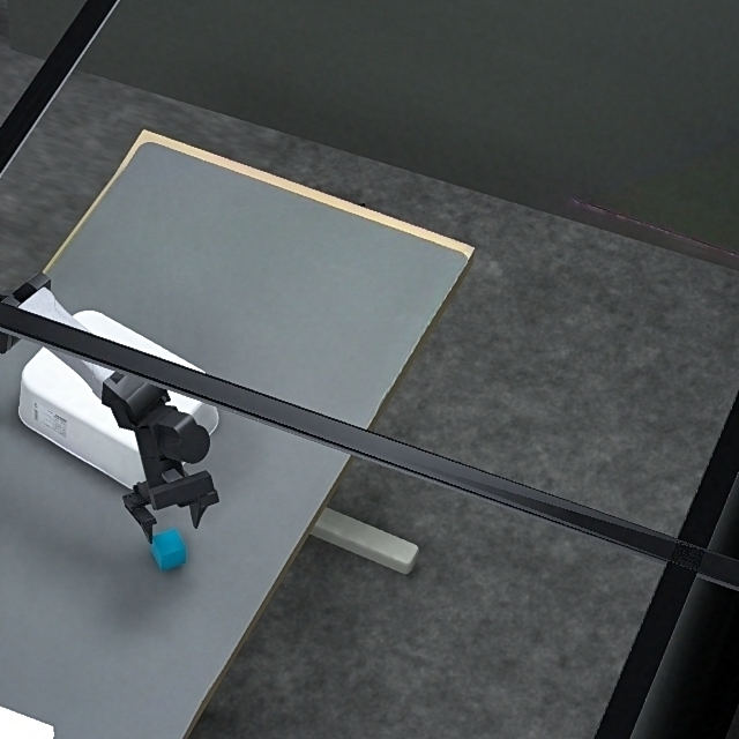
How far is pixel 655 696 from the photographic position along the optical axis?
316.6 centimetres

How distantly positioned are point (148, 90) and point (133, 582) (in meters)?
1.941

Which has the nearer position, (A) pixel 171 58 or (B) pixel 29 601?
(B) pixel 29 601

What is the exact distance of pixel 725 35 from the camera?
535.1 centimetres

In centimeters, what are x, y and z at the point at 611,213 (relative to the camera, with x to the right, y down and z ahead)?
(48.8, -31.6, 581.3)

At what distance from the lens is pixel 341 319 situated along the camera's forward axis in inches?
183.82

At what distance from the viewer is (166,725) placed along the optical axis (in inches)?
164.17

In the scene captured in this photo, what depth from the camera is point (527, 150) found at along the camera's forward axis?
5767mm

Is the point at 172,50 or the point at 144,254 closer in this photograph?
the point at 144,254

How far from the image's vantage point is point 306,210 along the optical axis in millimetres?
4814

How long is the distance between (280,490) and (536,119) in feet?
4.902

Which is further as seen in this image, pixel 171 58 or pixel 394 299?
pixel 171 58

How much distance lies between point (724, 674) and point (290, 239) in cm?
103.1

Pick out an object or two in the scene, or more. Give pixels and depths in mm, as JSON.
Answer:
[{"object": "blue cube", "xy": [166, 542], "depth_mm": 4325}]

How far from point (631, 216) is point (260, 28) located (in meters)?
0.835

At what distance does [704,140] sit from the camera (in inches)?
219.28

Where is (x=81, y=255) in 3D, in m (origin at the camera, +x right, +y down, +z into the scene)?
(-0.473, -0.187, 4.727)

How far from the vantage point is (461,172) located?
5883 millimetres
